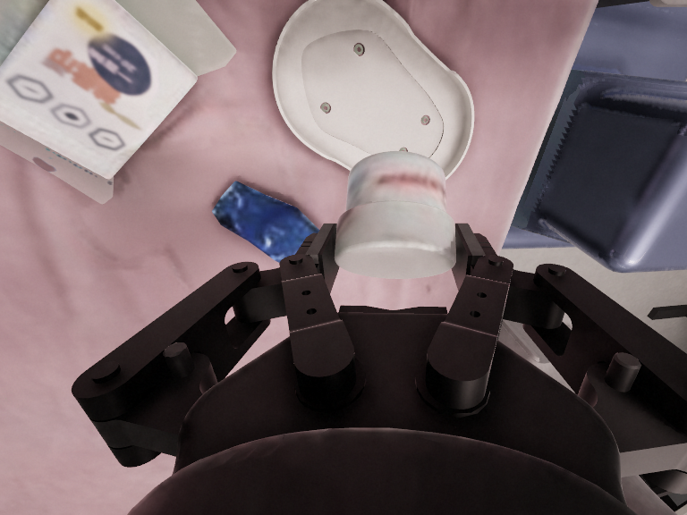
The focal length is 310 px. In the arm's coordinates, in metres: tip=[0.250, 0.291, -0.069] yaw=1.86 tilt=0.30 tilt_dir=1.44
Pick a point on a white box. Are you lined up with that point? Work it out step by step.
White box: at (84, 111)
Where the gripper would land: (384, 222)
Error right in the picture ≈ -0.174 m
Error up in the picture ≈ 0.052 m
Picture right, in the arm's axes = (cos(yaw), sin(yaw)) = (cos(1.86), sin(1.86)) = (-0.285, 0.958)
Picture up, in the arm's axes = (-sin(yaw), cos(yaw)) = (-0.958, -0.285)
Move = error right · picture right + error up · picture up = -0.174 · (-0.285, 0.958) + 0.052 · (-0.958, -0.285) = (0.000, -0.182) m
New position = tip + move = (0.250, 0.291) + (0.000, -0.182) = (0.250, 0.109) m
Distance to move = √(0.000² + (-0.182)²) = 0.182 m
Lined up (within 0.02 m)? 0.182 ≥ 0.02, so no
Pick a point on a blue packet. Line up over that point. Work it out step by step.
Blue packet: at (284, 220)
Where the gripper would land: (384, 222)
Error right in the picture ≈ -0.065 m
Error up in the picture ≈ -0.043 m
Picture right, in the arm's axes = (cos(yaw), sin(yaw)) = (cos(1.86), sin(1.86)) = (-0.285, 0.958)
Picture up, in the arm's axes = (-sin(yaw), cos(yaw)) = (-0.958, -0.285)
Move = error right · picture right + error up · picture up = -0.065 · (-0.285, 0.958) + (-0.043) · (-0.958, -0.285) = (0.060, -0.050) m
New position = tip + move = (0.250, 0.291) + (0.060, -0.050) = (0.310, 0.241) m
Distance to move = √(0.060² + (-0.050)²) = 0.078 m
Lined up already (within 0.02 m)? 0.078 ≥ 0.02, so no
